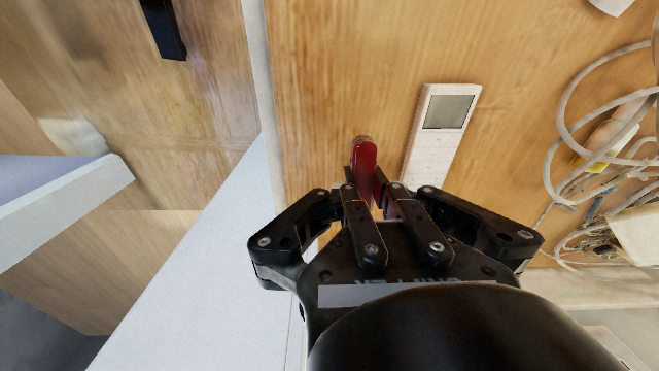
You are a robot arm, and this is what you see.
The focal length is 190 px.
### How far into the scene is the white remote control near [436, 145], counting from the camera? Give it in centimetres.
17.4 centimetres

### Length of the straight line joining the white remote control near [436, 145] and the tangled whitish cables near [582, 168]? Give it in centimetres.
11.0 centimetres

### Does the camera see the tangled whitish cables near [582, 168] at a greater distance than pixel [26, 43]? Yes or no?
no

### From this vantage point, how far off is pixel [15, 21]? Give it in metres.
0.660 metres

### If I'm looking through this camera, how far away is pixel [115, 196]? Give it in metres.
1.094 metres

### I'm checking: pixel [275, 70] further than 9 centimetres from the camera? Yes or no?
yes

